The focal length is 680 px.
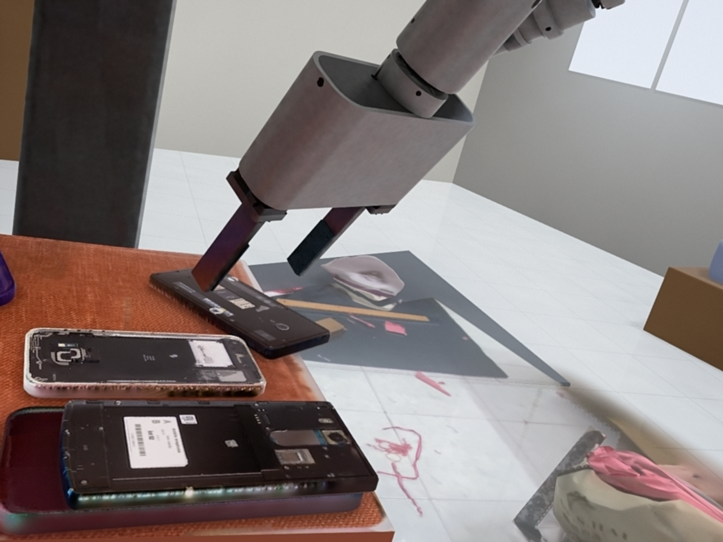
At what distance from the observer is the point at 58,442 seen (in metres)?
0.332

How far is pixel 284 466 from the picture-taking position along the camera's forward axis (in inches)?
13.53

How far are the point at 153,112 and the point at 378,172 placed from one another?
17.34 inches

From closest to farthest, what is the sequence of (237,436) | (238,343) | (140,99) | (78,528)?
(78,528), (237,436), (238,343), (140,99)

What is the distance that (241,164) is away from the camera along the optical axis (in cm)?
42.2

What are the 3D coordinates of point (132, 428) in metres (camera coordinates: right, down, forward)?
(-0.115, 0.079, 0.343)

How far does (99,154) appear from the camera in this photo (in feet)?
2.606

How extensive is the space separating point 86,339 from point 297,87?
20.9cm

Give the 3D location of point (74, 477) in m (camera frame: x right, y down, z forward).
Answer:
(-0.126, 0.091, 0.300)

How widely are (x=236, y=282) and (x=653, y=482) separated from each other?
0.972 m

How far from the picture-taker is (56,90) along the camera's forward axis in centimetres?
76.1

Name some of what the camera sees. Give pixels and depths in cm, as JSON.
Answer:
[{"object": "dark glossy touchscreen", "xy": [29, 460], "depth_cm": 31.5}, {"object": "white framed phone", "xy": [53, 376], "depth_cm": 38.8}, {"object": "black phone", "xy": [286, 327], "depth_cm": 52.8}]

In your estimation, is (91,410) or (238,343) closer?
(91,410)

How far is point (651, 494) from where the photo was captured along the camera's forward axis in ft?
3.901

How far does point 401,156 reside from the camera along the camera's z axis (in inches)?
18.03

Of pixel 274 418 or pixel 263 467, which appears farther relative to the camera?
pixel 274 418

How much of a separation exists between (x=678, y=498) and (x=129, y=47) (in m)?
1.134

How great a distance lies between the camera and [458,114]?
478 mm
